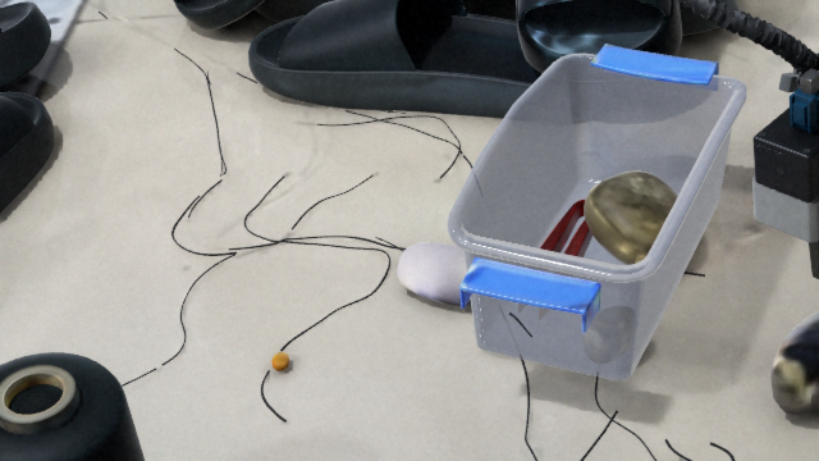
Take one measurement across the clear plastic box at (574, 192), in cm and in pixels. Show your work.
Actual size ≈ 13.0 cm
Endpoints: (483, 148), (694, 252)
Size in the image = √((694 - 483)² + (252 - 148)²) = 235 px
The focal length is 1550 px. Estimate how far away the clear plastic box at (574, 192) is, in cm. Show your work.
Distance = focal length × actual size / size in the image = 1550 × 13.0 / 235 = 85.7 cm
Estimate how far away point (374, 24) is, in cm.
101.3
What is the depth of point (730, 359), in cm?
79.8
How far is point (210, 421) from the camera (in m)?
0.796
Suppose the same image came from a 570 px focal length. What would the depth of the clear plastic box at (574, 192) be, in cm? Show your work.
Distance = focal length × actual size / size in the image = 570 × 13.0 / 235 = 31.5 cm
